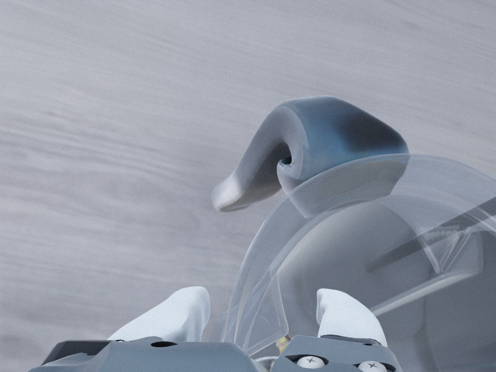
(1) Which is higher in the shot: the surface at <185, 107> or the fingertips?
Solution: the surface at <185, 107>
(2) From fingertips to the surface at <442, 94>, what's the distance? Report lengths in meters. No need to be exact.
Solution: 0.44 meters
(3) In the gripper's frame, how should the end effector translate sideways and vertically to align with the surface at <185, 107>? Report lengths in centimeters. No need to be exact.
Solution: left 5 centimeters, up 4 centimeters
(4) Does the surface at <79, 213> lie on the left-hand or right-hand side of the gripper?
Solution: left
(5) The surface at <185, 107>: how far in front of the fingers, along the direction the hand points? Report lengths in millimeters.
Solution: 275 millimeters
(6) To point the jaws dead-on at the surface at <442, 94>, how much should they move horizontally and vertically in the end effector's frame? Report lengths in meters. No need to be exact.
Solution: right 0.20 meters, up 0.04 meters
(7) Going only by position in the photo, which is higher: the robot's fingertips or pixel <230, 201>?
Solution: pixel <230, 201>
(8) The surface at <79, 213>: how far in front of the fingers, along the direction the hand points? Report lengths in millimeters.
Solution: 196 millimeters
